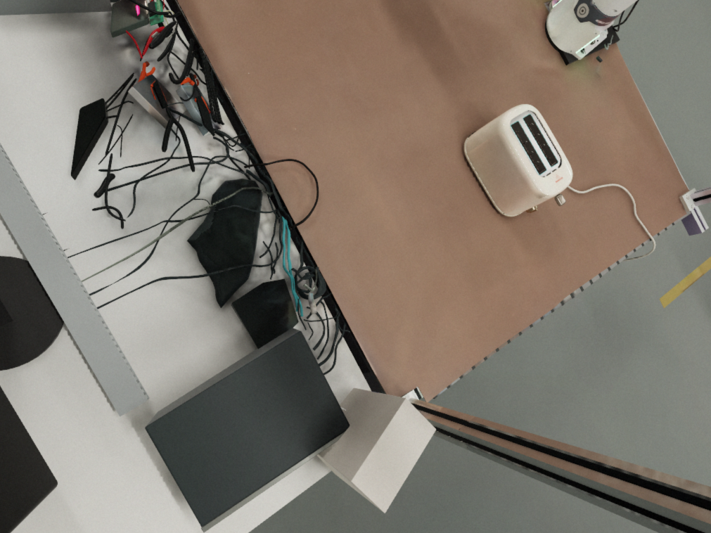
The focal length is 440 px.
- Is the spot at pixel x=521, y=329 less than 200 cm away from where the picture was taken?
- Yep.
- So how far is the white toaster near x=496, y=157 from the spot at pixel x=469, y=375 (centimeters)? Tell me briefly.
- That's roughly 111.9 cm.
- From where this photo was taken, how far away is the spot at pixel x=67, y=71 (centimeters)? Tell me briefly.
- The camera is 85.9 cm from the spot at pixel x=67, y=71.
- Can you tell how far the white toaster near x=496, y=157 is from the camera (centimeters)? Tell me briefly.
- It's roughly 101.5 cm from the lens.
